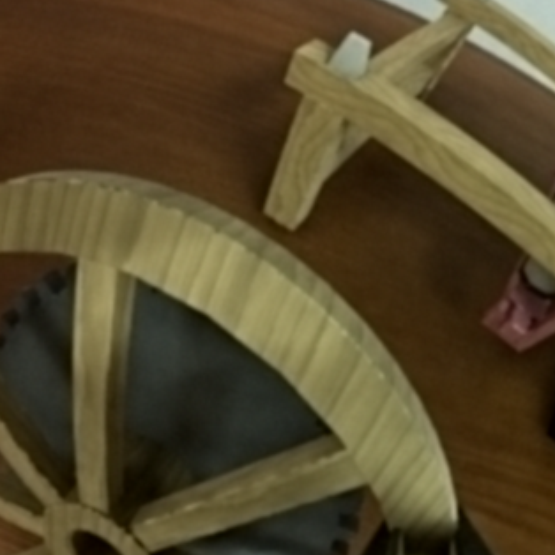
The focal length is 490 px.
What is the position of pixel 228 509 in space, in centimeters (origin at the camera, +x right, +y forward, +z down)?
(-1.0, 7.7, 3.9)

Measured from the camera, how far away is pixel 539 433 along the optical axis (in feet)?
0.737

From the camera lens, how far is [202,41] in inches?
12.70

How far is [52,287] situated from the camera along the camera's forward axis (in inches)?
4.13

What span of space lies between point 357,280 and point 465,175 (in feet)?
0.314

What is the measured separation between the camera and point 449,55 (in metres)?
0.277

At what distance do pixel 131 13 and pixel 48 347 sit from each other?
31.5 centimetres

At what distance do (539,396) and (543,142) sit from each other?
23.0 cm

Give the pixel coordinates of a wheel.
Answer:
(251,391)

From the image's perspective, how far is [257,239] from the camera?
0.220 feet

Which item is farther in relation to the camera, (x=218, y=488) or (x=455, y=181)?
(x=455, y=181)

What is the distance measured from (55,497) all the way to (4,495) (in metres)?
0.020

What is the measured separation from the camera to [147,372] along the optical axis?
104mm

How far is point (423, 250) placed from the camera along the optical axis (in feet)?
0.875

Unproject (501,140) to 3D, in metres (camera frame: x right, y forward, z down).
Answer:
(0.160, 0.339, -0.113)

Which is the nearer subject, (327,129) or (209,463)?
(209,463)

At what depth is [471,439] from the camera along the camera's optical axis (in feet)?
0.708
